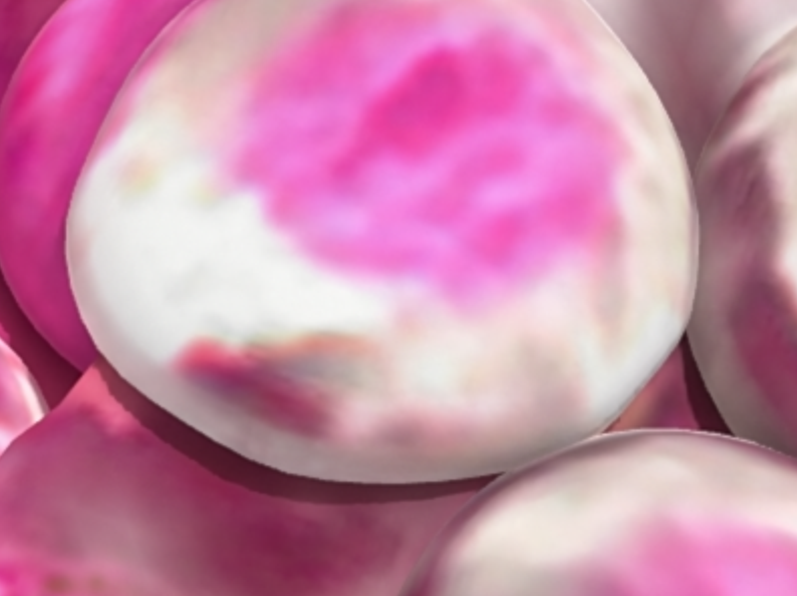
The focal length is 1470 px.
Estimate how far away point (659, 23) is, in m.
0.216
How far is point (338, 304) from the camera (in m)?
0.185
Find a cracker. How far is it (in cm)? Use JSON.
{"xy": [494, 159], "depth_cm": 19.5}
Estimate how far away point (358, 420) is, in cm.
18.1
